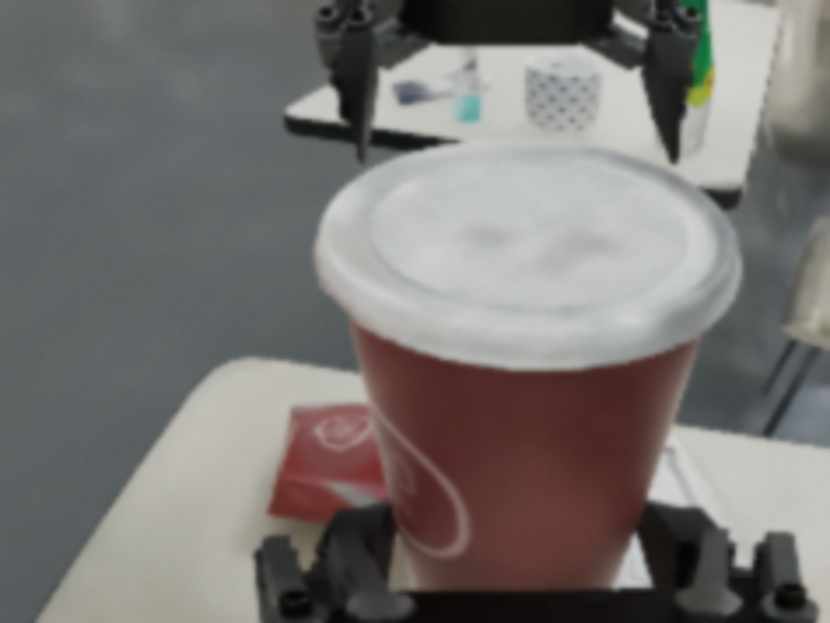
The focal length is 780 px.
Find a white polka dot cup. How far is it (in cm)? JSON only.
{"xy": [558, 103], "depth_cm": 84.9}
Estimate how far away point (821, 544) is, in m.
0.413
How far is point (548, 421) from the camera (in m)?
0.143
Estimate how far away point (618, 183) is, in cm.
17.6
